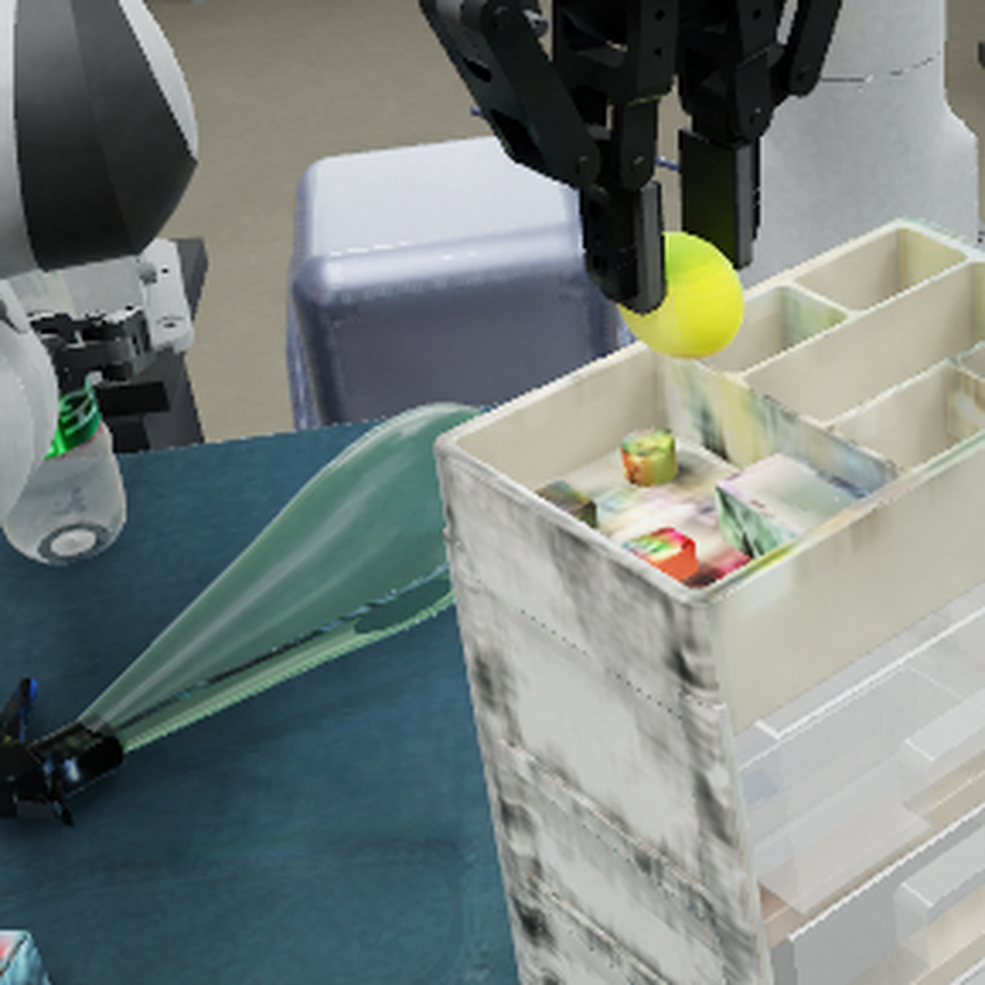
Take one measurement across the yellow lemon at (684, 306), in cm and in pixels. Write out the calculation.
Actual size ≈ 3.2 cm
Opposite edges: (656, 350), (721, 252)
Apparent size = √((721 − 656)² + (350 − 252)²) = 118 px
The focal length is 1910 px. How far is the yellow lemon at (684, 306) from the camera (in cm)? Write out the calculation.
Depth = focal length × actual size ÷ apparent size = 1910 × 3.2 ÷ 118 = 51.8 cm
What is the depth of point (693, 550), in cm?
56.8
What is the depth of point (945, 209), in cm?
111.4
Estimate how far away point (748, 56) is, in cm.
48.8
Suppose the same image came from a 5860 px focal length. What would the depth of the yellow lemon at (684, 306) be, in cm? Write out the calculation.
Depth = focal length × actual size ÷ apparent size = 5860 × 3.2 ÷ 118 = 158.9 cm
